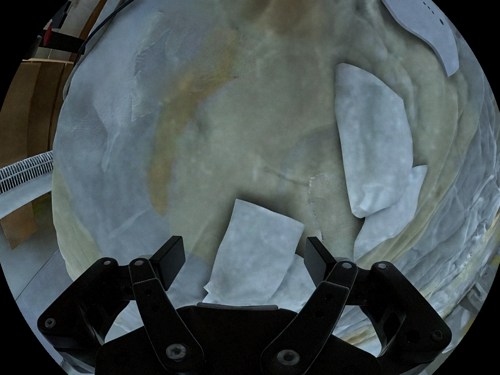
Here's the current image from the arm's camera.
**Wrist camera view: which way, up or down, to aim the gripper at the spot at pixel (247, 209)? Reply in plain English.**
For the fingers to point right at the spot at pixel (247, 209), the wrist-cam view says move up.

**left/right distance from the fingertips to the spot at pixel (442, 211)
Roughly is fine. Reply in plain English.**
Seen from the wrist camera, the spot at pixel (442, 211) is offset from the fingertips by 32 cm right.

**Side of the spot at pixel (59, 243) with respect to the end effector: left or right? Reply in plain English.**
The side of the gripper that the spot at pixel (59, 243) is on is the left.

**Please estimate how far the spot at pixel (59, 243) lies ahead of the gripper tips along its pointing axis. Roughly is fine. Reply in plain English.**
The gripper's remaining advance to be level with the spot at pixel (59, 243) is 4 cm.

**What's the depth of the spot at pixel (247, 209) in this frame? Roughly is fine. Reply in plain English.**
The camera is separated from the spot at pixel (247, 209) by 14 cm.

